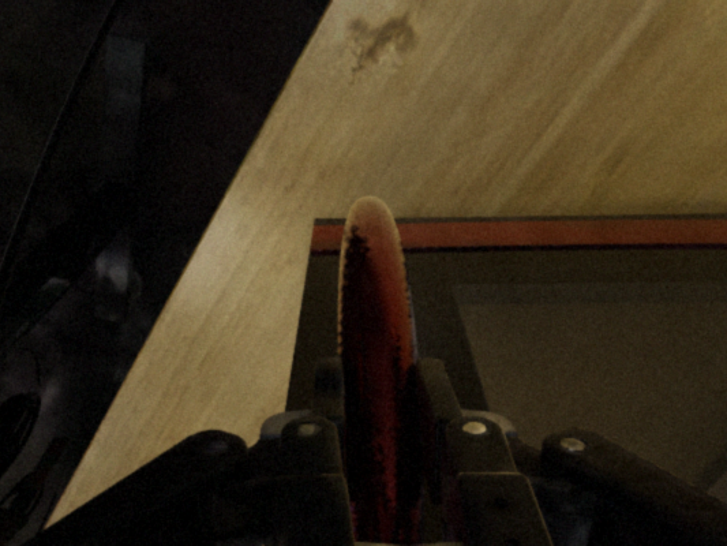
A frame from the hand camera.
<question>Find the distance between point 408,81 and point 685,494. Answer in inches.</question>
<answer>It comes to 11.4in.</answer>
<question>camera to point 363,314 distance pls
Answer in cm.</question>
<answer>The camera is 17.7cm from point 363,314.</answer>
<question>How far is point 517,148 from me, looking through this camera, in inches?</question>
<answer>Roughly 14.4in from the viewpoint.</answer>
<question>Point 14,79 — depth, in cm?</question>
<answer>Depth: 113.7cm.</answer>
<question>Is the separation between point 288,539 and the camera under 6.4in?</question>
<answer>yes</answer>
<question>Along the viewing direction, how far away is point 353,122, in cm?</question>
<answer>Its depth is about 35.9cm.</answer>
